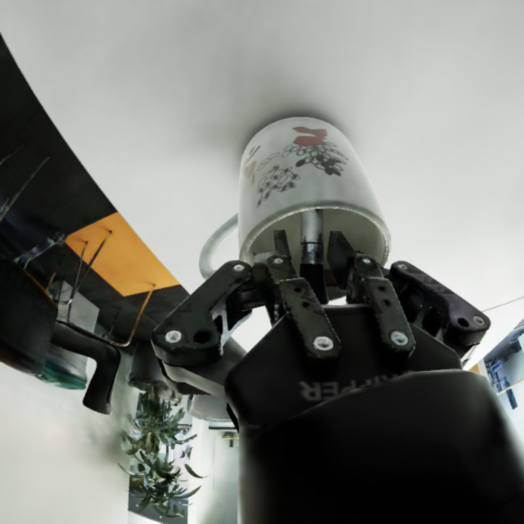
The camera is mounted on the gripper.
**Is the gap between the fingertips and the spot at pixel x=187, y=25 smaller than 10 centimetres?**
No.

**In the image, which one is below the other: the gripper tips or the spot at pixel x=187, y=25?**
The gripper tips.

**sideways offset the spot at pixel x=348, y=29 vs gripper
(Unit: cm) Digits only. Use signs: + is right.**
3.0

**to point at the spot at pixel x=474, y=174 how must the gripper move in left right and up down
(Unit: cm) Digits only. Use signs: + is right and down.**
(19.0, -4.9)

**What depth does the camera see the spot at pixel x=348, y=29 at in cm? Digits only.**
12.7

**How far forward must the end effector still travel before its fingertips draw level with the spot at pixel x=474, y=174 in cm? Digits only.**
6.4

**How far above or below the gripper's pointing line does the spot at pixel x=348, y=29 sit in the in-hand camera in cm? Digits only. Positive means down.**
-14.6

